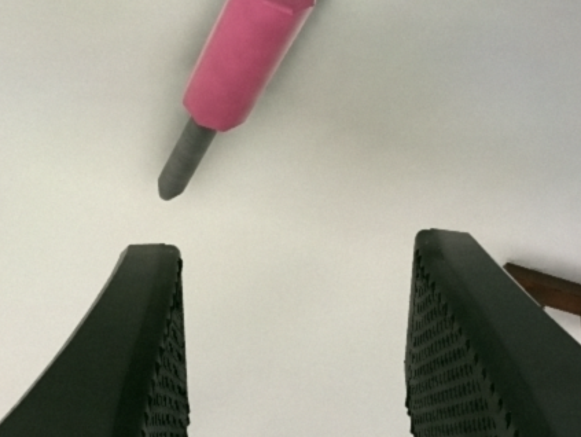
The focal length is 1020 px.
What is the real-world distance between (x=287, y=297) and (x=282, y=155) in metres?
0.053

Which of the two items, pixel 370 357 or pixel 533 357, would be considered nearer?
pixel 533 357

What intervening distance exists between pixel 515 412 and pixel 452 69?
0.372 feet

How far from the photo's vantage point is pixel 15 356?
281 mm

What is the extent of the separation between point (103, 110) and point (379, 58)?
0.182ft

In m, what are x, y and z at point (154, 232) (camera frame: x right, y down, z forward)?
(-0.031, 0.003, 0.231)

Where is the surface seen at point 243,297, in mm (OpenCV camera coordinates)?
(-11, 19, 250)

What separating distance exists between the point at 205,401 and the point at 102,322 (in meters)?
0.206

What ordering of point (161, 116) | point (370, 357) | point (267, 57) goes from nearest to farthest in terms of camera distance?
point (267, 57), point (161, 116), point (370, 357)

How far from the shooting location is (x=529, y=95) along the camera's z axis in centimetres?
18.9

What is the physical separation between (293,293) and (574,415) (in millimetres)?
169

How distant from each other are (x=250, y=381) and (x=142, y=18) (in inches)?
5.23

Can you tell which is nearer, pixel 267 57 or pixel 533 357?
pixel 533 357

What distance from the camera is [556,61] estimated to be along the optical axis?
182mm

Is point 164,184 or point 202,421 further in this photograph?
point 202,421

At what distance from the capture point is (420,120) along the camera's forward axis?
0.196 meters

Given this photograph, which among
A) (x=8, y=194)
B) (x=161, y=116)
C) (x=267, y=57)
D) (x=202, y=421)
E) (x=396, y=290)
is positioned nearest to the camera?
(x=267, y=57)

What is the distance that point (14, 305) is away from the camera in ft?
0.853

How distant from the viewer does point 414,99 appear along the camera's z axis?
0.192 m

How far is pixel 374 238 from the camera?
228 millimetres

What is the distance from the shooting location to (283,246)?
23.2 cm

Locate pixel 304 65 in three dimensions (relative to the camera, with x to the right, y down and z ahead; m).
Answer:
(0.003, -0.028, 0.186)

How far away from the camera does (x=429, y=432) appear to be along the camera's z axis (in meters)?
0.111
